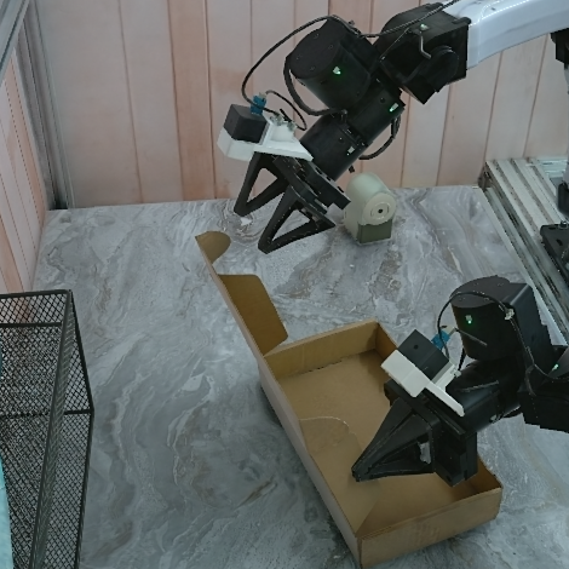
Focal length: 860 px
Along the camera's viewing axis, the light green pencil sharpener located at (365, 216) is 126 cm out.
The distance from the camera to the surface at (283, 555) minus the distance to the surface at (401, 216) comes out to -48 cm.
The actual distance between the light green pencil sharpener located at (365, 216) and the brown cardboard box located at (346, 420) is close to 36 cm.
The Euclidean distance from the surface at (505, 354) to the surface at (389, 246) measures 51 cm.
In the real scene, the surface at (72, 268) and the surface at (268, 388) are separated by 40 cm, point to point.
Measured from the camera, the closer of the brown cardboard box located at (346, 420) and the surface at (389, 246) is the brown cardboard box located at (346, 420).
